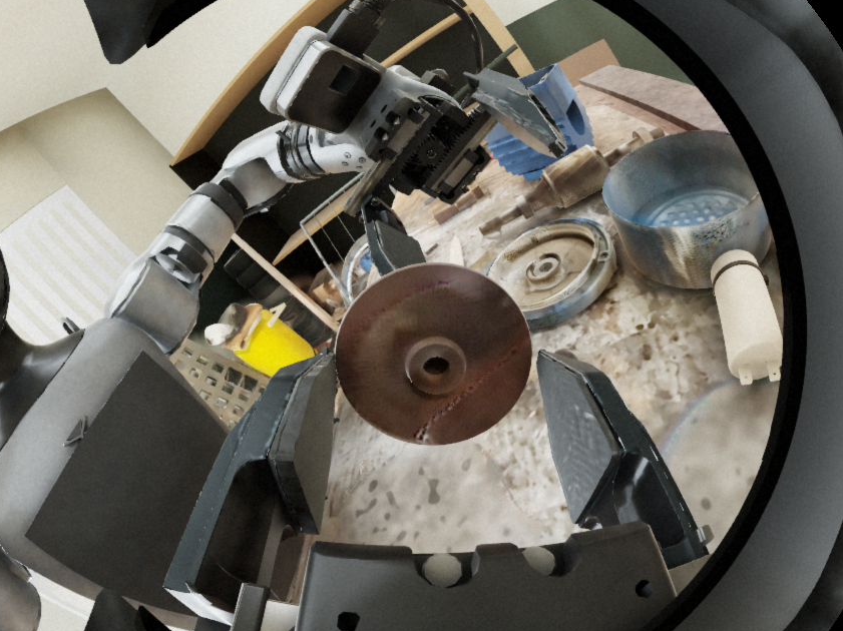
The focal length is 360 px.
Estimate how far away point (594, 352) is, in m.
0.206
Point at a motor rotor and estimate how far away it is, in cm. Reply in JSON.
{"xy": [583, 164], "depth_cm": 28.0}
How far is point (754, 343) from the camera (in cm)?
10.6
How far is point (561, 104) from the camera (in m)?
0.298
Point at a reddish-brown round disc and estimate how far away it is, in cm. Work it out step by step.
Position in the image: (439, 331)
Endpoints: (334, 354), (532, 354)
Span in pixels = 532 − 334 = 198 px
Real span ≈ 6.0 cm
Depth = focal length × real span ÷ span in pixels = 360 × 6.0 ÷ 198 = 10.9 cm
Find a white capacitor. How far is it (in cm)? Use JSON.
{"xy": [751, 293], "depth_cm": 11.6}
